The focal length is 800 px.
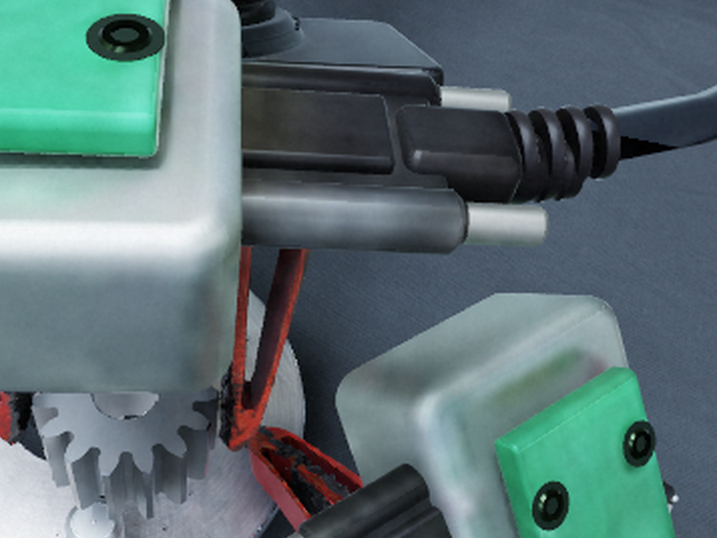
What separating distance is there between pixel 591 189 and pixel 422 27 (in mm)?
126

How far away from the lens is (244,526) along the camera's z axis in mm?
223

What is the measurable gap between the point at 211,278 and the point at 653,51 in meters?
0.418

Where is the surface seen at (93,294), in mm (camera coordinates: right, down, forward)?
(-23, 2, 66)

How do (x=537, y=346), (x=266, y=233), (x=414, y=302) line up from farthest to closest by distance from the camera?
(x=414, y=302)
(x=537, y=346)
(x=266, y=233)

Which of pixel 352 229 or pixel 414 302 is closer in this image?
pixel 352 229

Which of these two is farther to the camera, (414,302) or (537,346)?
(414,302)

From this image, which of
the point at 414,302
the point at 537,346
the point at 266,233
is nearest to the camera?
the point at 266,233

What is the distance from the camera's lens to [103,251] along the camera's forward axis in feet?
0.207

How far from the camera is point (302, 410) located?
25.2 cm

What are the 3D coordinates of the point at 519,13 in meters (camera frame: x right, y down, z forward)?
(0.080, -0.132, 0.444)

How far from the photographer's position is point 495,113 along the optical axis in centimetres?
8.7

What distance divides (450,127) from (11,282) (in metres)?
0.045

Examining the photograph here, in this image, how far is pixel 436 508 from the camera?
120mm

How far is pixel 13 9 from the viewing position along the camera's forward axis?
0.071 meters

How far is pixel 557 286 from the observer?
1.047ft

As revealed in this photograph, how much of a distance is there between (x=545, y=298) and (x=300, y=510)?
0.308 feet

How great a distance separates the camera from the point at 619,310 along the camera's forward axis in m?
0.317

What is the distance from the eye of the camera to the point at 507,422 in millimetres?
124

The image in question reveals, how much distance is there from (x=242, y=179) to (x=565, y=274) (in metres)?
0.264

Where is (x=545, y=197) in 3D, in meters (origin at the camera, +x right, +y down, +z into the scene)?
(0.019, -0.007, 0.088)
